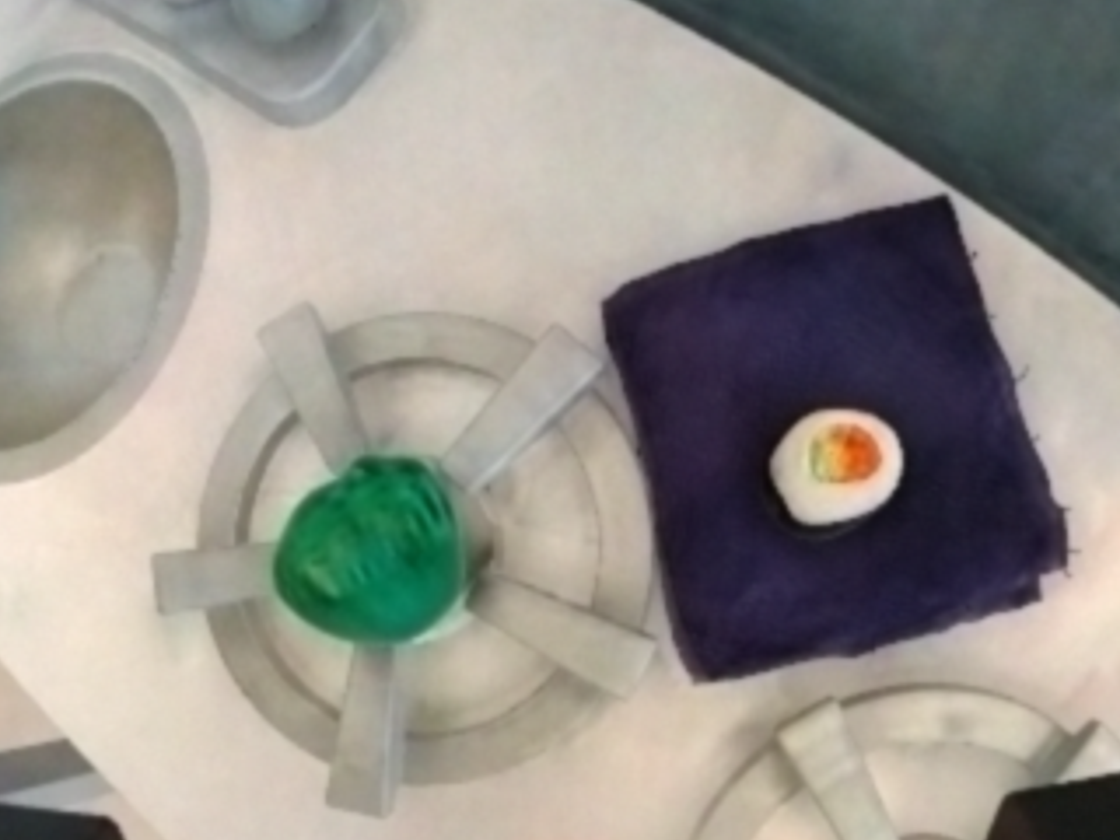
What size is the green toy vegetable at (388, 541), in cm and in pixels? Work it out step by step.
True size ≈ 4.4 cm
Edges: (308, 622), (440, 490)
Size in the image = sqrt((440 - 308)^2 + (622 - 490)^2) = 187 px
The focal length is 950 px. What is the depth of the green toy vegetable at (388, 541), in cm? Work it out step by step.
Depth = focal length * true size / size in the image = 950 * 4.4 / 187 = 22.4 cm
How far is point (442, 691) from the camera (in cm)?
24.9
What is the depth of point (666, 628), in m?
0.244
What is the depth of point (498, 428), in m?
0.237
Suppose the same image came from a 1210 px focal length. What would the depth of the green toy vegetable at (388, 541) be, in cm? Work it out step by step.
Depth = focal length * true size / size in the image = 1210 * 4.4 / 187 = 28.5 cm
